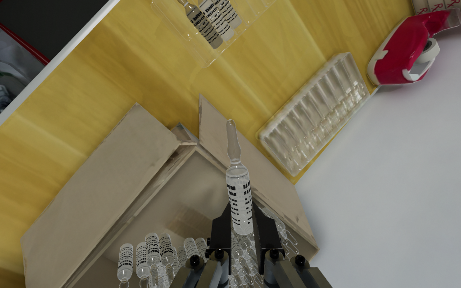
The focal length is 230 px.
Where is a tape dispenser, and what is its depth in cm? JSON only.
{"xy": [401, 56], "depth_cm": 37.9}
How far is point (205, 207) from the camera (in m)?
0.372
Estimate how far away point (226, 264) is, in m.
0.121
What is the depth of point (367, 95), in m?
0.410
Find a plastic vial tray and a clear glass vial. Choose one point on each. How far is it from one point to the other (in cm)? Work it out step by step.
Plastic vial tray: at (333, 103), depth ≈ 38.9 cm
Clear glass vial: at (236, 177), depth ≈ 16.6 cm
Difference in the image plane ≈ 19.5 cm
Depth difference = 38.9 - 16.6 = 22.3 cm
Distance = sqrt(difference in the image plane^2 + depth difference^2) = sqrt(19.5^2 + 22.3^2) = 29.6 cm
